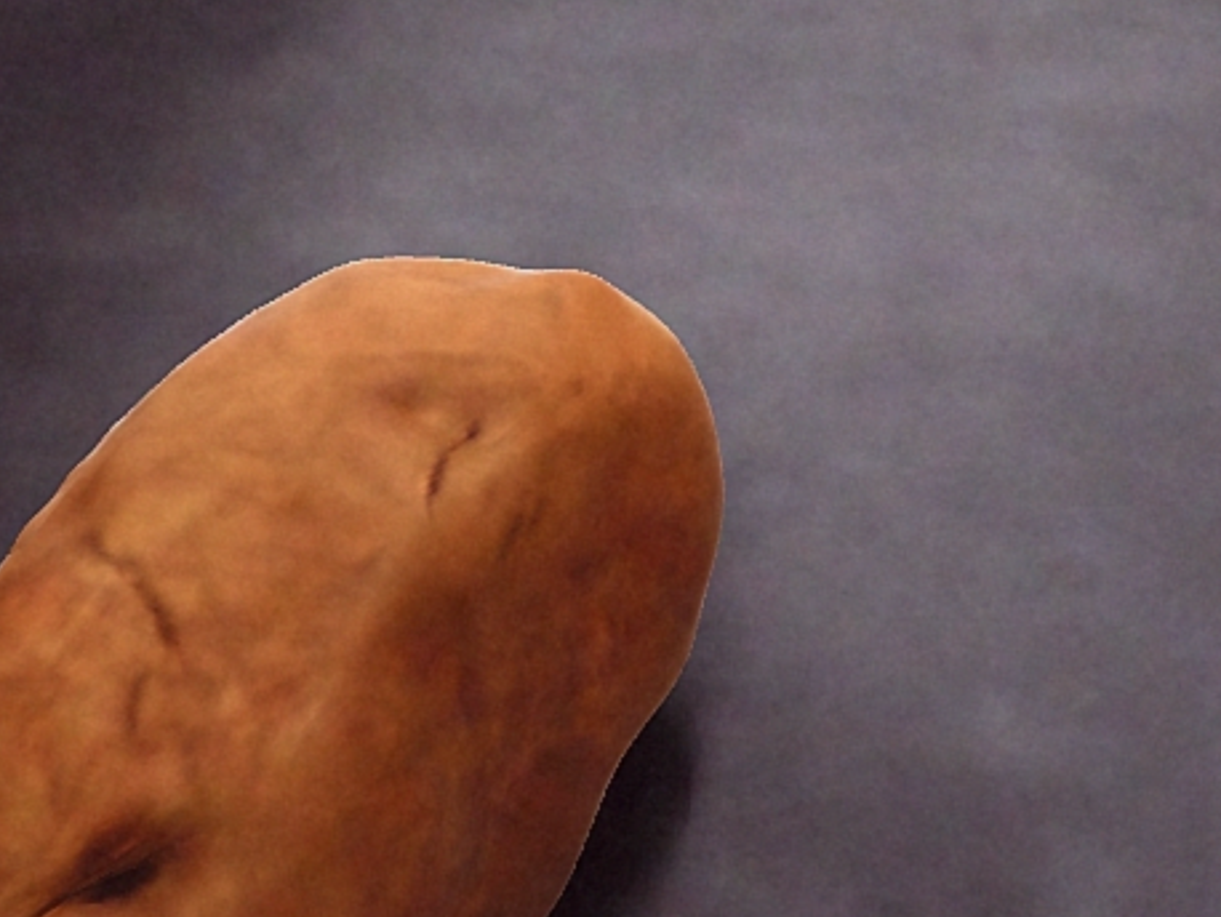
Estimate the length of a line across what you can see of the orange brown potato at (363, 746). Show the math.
True span ≈ 5.9 cm
Endpoints: (8, 554), (576, 861)
Apparent span = sqrt((576 - 8)^2 + (861 - 554)^2) = 646 px
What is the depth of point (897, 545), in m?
0.245
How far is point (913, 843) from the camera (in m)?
0.216
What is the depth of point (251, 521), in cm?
17.8
